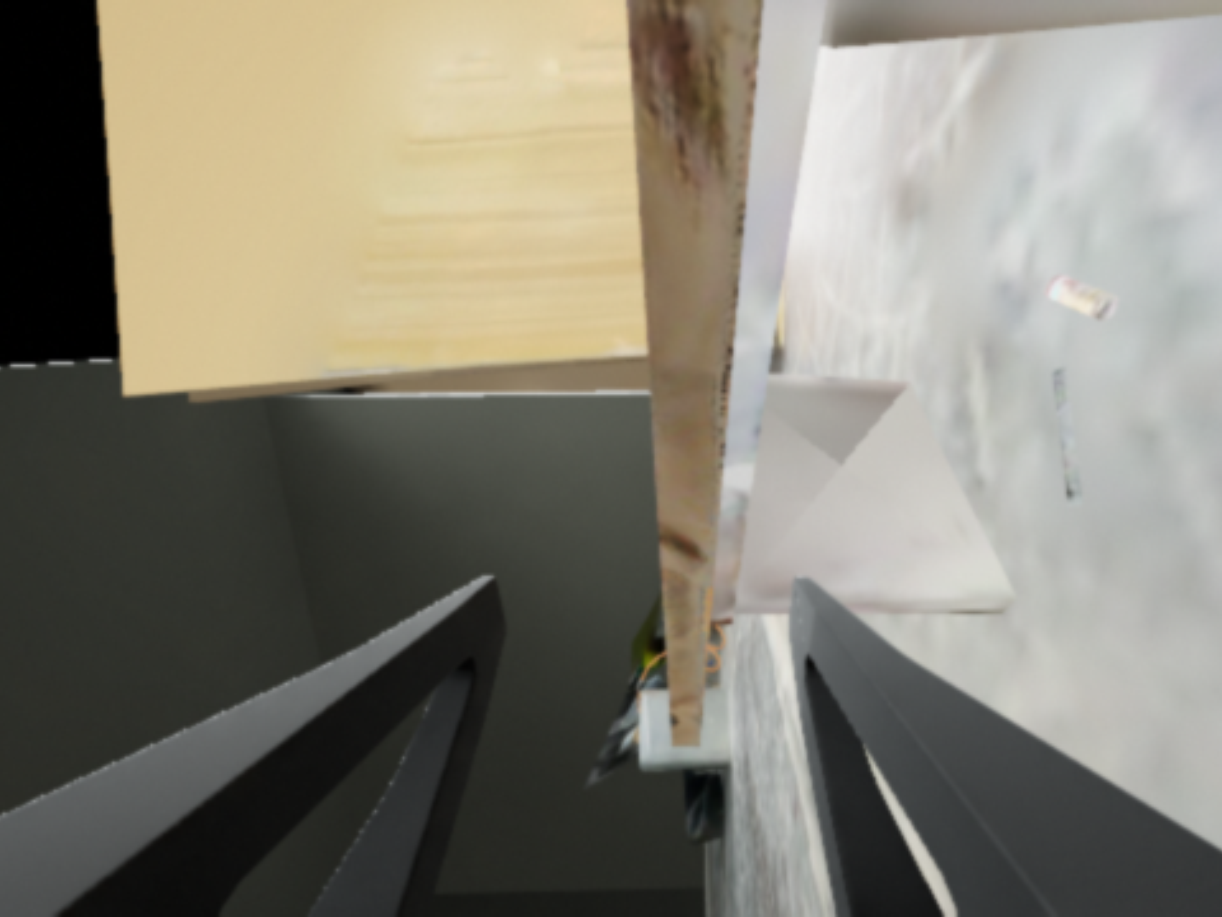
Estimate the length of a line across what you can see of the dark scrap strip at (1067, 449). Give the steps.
Real span ≈ 7.4 cm
Edge pixels: (1058, 369), (1075, 506)
Span in the image = √((1075 - 1058)² + (506 - 369)²) = 138 px
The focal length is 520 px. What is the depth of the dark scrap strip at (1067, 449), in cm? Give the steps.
Distance = focal length · real span / span in the image = 520 · 7.4 / 138 = 27.9 cm
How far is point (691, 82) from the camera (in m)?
0.078
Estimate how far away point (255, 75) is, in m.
0.969
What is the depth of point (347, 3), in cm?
97.4
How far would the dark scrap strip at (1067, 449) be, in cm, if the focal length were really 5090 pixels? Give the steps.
Distance = focal length · real span / span in the image = 5090 · 7.4 / 138 = 272.9 cm
